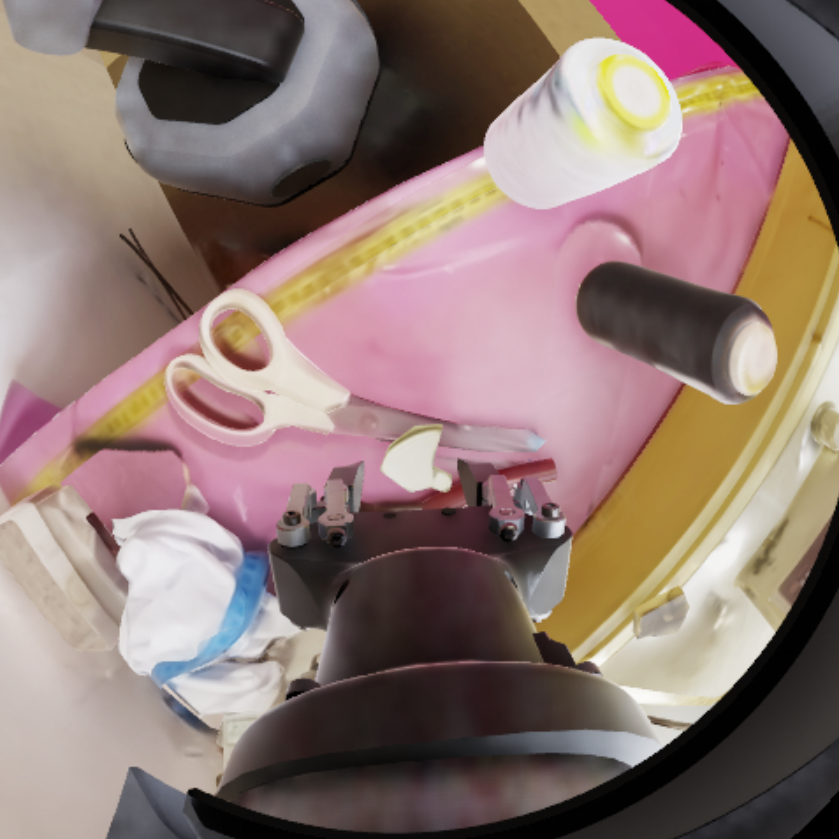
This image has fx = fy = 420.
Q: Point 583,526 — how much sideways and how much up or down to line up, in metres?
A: 0.117 m right, 0.051 m down
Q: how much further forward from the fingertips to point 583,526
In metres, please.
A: 0.012 m
